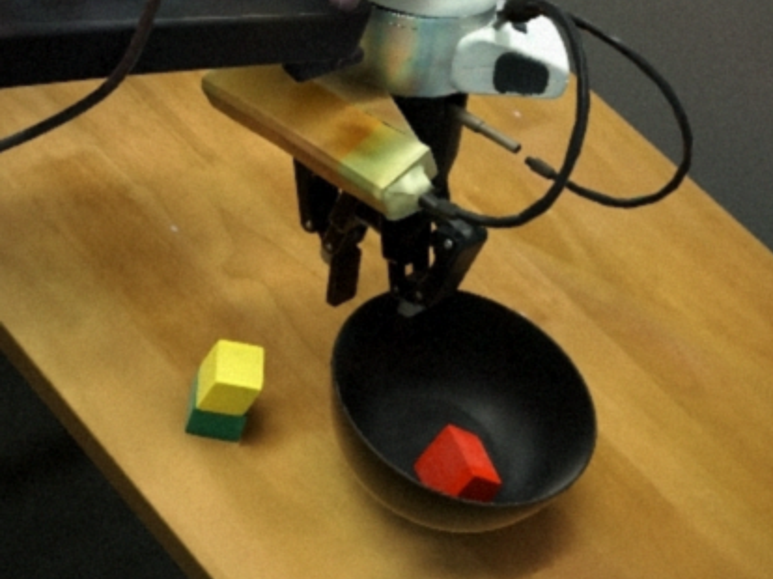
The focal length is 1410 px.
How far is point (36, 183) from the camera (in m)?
0.935
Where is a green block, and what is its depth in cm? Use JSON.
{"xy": [206, 423], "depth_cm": 83.6}
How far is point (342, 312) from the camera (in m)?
0.956
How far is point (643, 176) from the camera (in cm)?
119.3
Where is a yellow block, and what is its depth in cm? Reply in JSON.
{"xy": [228, 361], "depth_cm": 82.3}
